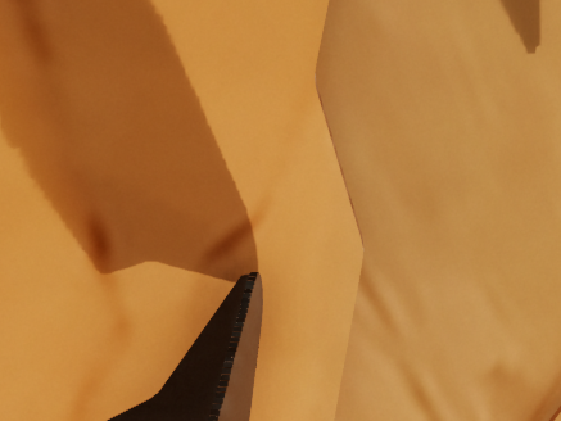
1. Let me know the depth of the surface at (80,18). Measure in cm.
The surface at (80,18) is at a depth of 14.1 centimetres.
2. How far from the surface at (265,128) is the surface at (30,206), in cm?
The estimated distance from the surface at (265,128) to the surface at (30,206) is 3.2 centimetres.
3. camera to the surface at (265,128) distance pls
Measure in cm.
The image puts the surface at (265,128) at a depth of 15.6 centimetres.
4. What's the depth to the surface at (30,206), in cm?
The z-distance from the camera to the surface at (30,206) is 14.7 centimetres.
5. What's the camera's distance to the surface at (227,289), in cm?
Along the camera's viewing axis, the surface at (227,289) is 16.2 centimetres out.
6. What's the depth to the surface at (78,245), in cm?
The surface at (78,245) lies at roughly 15.1 centimetres from the camera.
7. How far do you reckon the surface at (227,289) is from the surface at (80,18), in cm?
distance from the surface at (227,289) to the surface at (80,18) is roughly 4.4 centimetres
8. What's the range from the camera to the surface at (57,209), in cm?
The scene depth at the surface at (57,209) is 14.8 centimetres.
